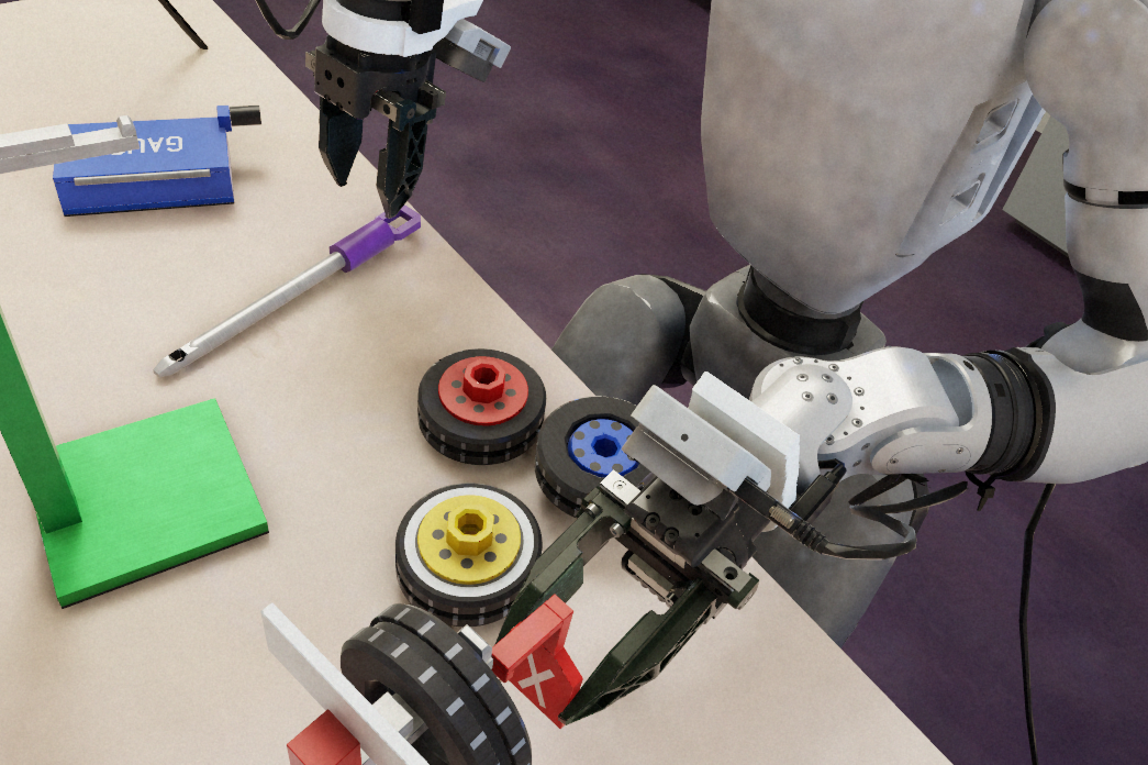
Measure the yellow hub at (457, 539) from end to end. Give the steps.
True span ≈ 5.0 cm
Opposite edges: (417, 539), (520, 539)
Span in pixels = 520 - 417 = 103 px
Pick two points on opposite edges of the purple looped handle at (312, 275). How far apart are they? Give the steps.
True span ≈ 19.8 cm
Opposite edges: (154, 373), (415, 212)
Span in pixels = √((415 - 154)² + (373 - 212)²) = 307 px
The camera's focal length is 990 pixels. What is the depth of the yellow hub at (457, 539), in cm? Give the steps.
Distance = focal length × true span / span in pixels = 990 × 5.0 / 103 = 48.1 cm
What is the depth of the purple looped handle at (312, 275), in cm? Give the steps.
Distance = focal length × true span / span in pixels = 990 × 19.8 / 307 = 63.9 cm
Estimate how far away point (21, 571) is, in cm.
46.9
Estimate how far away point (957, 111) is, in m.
0.520
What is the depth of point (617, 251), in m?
1.951
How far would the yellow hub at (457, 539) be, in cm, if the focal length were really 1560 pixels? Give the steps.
Distance = focal length × true span / span in pixels = 1560 × 5.0 / 103 = 75.7 cm
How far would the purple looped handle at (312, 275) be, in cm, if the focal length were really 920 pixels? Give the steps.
Distance = focal length × true span / span in pixels = 920 × 19.8 / 307 = 59.3 cm
